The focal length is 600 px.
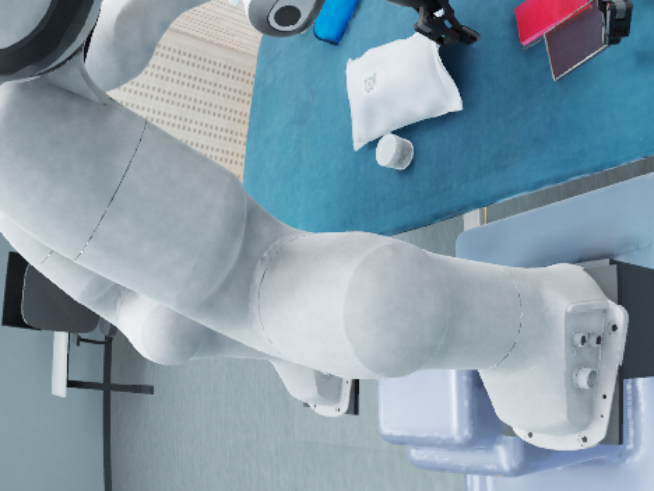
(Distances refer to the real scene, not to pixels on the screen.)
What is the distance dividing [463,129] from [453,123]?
0.026 metres

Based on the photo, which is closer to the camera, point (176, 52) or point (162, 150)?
point (162, 150)

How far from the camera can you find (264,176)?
4.726 feet

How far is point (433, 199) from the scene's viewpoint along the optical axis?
2.950 feet

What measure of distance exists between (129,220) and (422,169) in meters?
0.641

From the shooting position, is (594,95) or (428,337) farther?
(594,95)

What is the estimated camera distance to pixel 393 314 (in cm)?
37.7

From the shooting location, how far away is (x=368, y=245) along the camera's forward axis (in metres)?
0.401

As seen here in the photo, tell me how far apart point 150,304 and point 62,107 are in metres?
0.503

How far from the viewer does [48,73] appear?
13.92 inches

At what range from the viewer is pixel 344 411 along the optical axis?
100.6 cm

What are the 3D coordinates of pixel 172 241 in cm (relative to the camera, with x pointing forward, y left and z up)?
(37.8, 10.0, 0.2)

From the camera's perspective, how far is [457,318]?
0.488 metres

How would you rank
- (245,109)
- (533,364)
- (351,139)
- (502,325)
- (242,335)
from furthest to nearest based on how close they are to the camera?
(245,109)
(351,139)
(533,364)
(502,325)
(242,335)

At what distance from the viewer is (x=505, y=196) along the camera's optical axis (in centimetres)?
77.4

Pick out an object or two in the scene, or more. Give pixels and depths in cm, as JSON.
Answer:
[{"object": "white zip bag", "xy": [390, 73], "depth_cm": 90.3}]

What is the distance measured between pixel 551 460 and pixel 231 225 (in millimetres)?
644

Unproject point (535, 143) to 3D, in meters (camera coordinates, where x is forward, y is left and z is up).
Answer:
(0.740, -0.271, 0.134)
